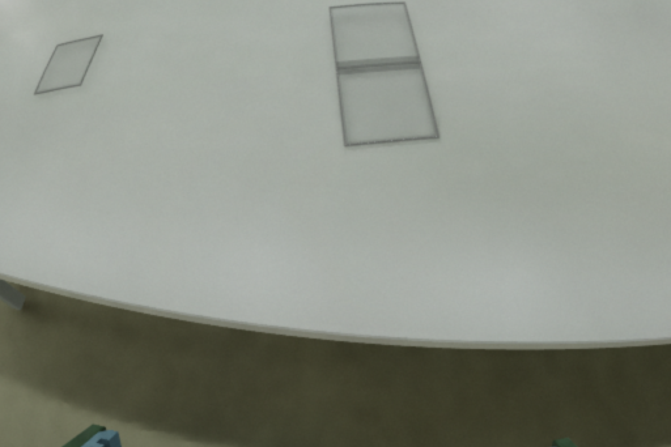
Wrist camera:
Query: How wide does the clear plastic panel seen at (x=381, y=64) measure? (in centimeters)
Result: 5.1cm
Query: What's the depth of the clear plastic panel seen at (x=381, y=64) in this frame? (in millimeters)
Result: I'd estimate 235mm.
